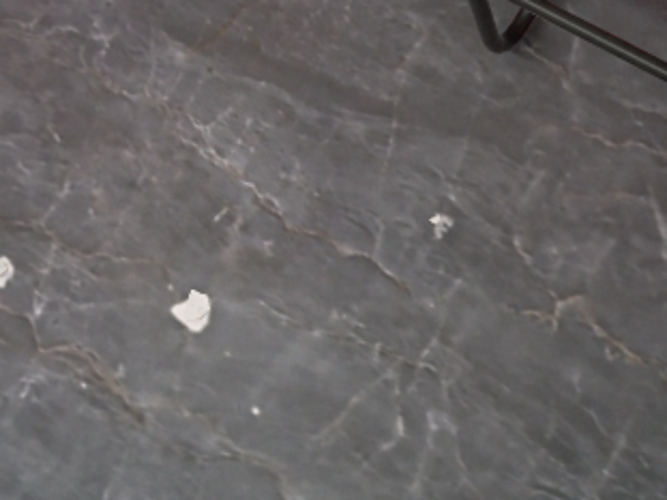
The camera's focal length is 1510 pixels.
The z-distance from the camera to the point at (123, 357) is 34 cm.
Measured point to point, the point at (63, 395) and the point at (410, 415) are 8 cm apart.
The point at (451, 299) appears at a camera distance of 34 cm.
